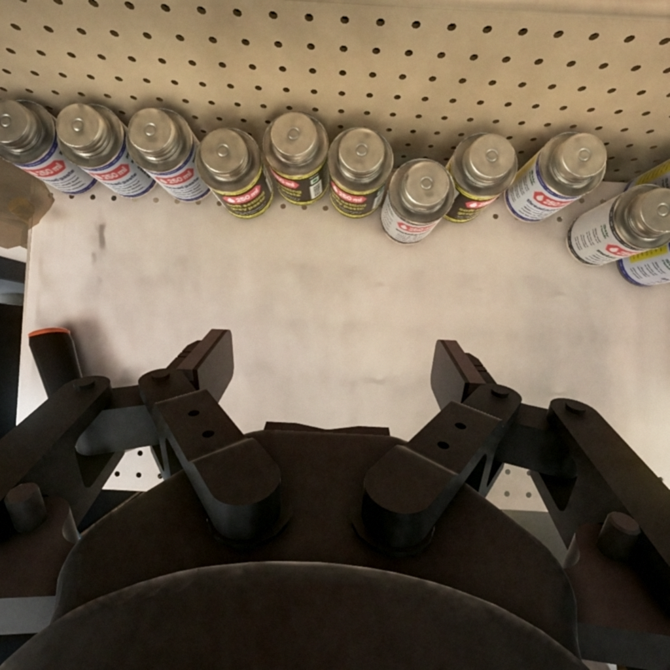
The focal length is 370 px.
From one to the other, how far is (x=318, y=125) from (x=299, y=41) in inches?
3.48

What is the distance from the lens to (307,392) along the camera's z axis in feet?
1.461

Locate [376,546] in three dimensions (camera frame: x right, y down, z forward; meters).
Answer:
(0.007, 0.035, 0.061)

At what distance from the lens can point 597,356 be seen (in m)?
0.445

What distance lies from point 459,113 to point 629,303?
0.302m

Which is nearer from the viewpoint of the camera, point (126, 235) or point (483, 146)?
point (483, 146)

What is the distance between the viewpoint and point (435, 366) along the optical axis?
150 mm

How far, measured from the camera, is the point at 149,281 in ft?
1.475

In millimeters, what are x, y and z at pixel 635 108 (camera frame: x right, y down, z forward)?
(273, -206, 341)

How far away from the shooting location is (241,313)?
1.470 feet

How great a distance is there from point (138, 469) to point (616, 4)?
594mm

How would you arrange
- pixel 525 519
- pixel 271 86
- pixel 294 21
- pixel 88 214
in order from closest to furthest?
pixel 294 21, pixel 271 86, pixel 88 214, pixel 525 519

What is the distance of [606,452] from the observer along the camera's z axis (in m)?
0.086

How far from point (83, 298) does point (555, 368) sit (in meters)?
0.570

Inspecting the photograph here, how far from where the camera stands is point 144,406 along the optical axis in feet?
0.342

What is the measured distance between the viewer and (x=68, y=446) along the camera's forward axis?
8.6 cm
